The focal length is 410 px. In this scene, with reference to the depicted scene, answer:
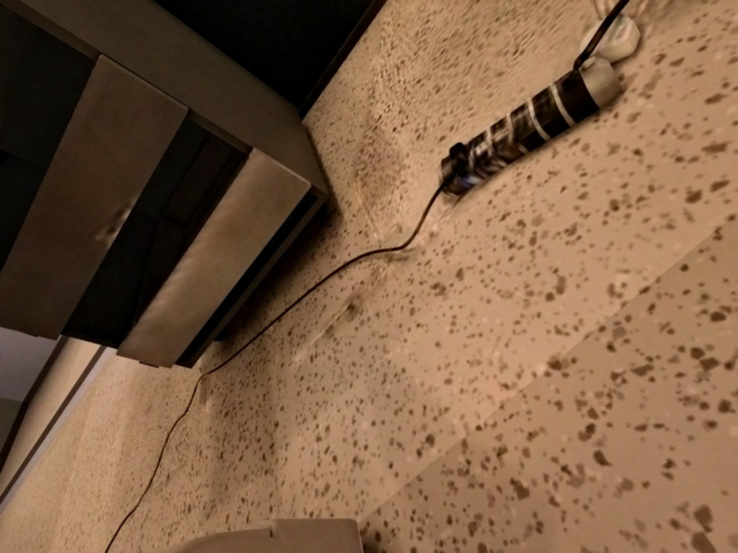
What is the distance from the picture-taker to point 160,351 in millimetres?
1008

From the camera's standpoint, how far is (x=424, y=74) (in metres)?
0.91

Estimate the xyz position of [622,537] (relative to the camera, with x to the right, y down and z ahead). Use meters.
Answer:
(0.211, 0.217, 0.345)

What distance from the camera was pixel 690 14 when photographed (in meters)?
0.49

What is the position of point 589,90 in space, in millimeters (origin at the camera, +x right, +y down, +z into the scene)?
(271, -229, 510)

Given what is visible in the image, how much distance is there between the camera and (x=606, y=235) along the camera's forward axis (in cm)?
45.7

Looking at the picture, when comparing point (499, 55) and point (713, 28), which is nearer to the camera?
point (713, 28)

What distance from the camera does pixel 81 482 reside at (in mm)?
1733

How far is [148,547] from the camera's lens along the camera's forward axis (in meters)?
1.01

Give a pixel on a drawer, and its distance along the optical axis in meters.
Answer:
[180, 289], 0.908 meters

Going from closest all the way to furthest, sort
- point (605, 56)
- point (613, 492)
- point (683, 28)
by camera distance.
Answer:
point (613, 492) < point (683, 28) < point (605, 56)

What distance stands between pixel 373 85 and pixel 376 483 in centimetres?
94.4

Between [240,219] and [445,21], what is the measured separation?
2.085ft

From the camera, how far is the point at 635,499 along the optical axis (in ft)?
1.14

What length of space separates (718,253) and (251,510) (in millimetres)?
786

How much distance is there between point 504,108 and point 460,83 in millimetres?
163

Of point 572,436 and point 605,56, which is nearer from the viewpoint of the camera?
point 572,436

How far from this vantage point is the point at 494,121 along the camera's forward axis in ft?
2.20
